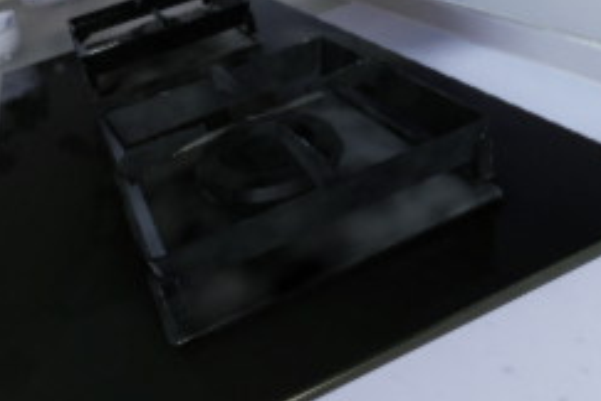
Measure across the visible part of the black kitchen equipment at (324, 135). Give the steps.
Real size ~ 21.8 cm
Edge pixels: (133, 220), (435, 86)
Size in pixels = sqrt((435 - 133)**2 + (220 - 86)**2) = 330 px
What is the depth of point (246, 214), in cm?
38.2
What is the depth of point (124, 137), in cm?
48.1
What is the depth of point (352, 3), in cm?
79.6
